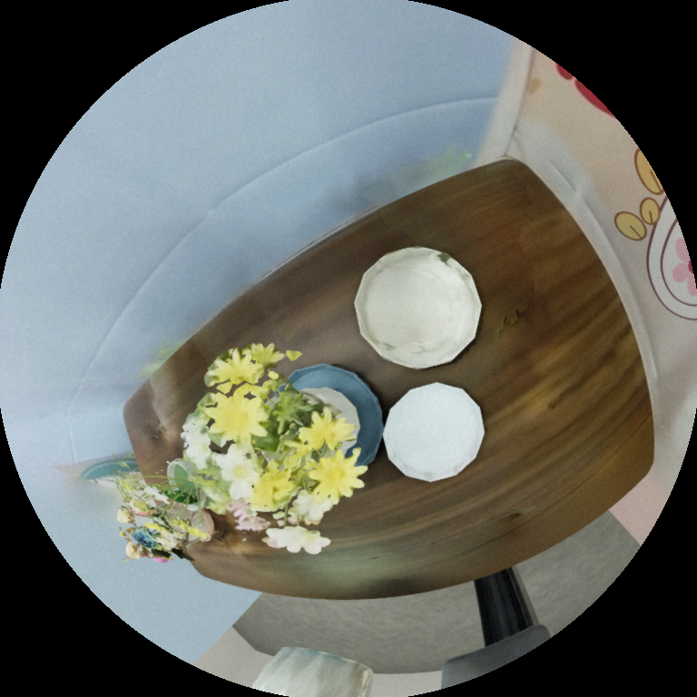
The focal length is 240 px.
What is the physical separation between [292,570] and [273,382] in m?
0.377

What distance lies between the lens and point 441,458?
243 millimetres

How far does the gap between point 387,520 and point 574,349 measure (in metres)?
0.319

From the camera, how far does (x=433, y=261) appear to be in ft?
0.863

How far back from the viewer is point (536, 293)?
22.8cm

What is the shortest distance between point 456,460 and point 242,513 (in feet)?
0.738

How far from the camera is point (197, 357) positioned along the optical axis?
0.350 meters

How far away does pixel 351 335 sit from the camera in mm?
284

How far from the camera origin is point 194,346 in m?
0.353

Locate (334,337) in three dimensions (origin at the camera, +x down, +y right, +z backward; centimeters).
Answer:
(-1.4, -1.7, -29.0)

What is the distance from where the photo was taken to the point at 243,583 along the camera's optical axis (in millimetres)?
304

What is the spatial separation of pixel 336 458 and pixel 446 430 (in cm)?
16.4

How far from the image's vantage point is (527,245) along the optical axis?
233mm

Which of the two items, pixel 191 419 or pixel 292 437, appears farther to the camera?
pixel 292 437

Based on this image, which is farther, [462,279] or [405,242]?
[405,242]

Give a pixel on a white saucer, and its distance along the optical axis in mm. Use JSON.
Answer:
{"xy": [425, 328], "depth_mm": 260}

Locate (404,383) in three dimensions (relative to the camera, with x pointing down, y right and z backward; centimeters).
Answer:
(3.9, 6.2, -26.4)
